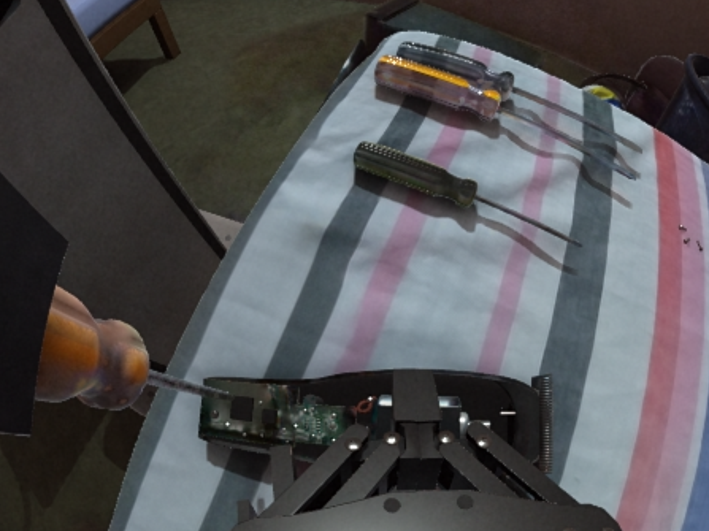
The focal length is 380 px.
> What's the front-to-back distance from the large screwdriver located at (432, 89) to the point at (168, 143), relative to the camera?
95.5 cm
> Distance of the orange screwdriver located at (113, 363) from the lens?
4.5 cm
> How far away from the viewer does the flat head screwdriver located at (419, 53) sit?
22.5 cm
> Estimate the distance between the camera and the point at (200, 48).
143.6 cm
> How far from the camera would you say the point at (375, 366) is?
16.2 cm
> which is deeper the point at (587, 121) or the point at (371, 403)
the point at (587, 121)
